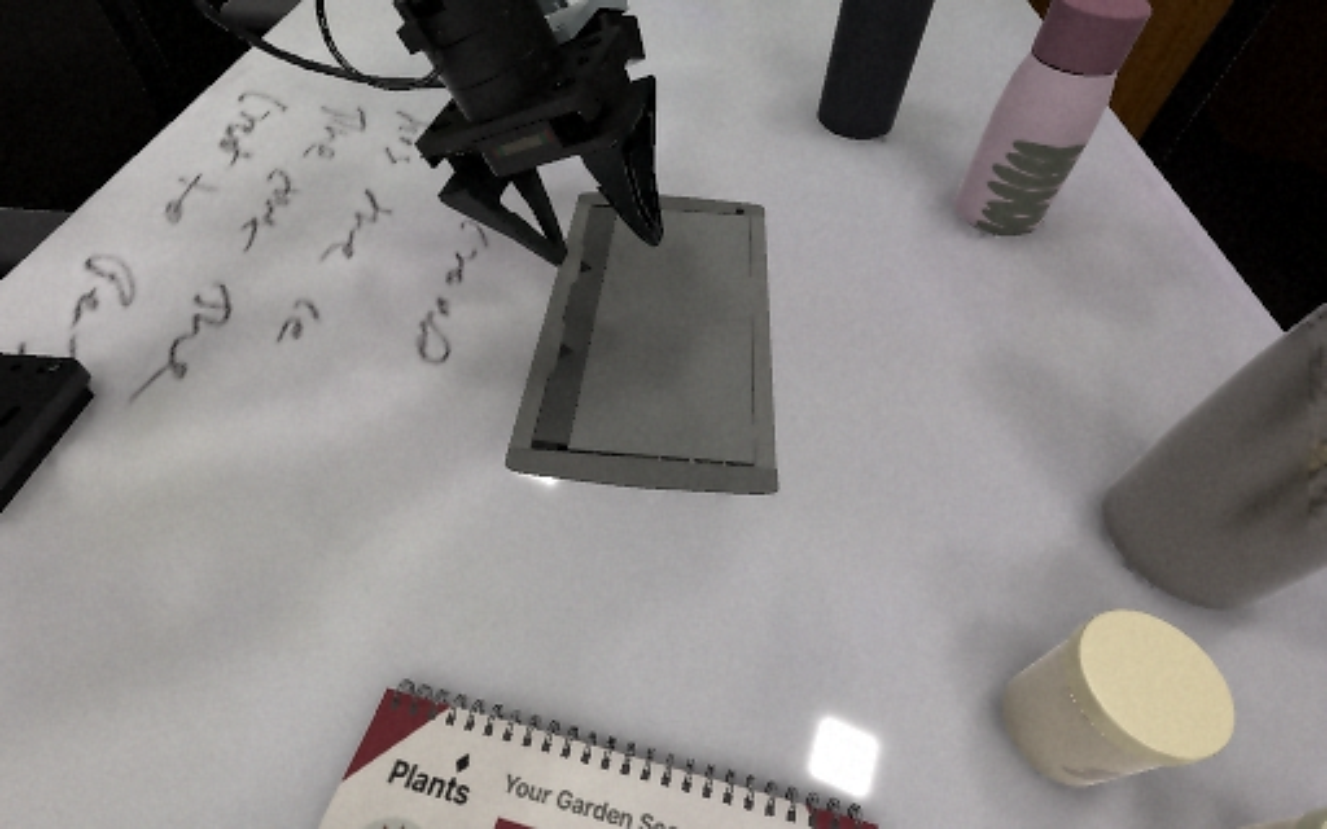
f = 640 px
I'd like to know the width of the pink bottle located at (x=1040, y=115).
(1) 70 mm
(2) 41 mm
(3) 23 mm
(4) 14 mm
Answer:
1
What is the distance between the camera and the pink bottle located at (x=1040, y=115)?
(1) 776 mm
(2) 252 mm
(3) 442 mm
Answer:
3
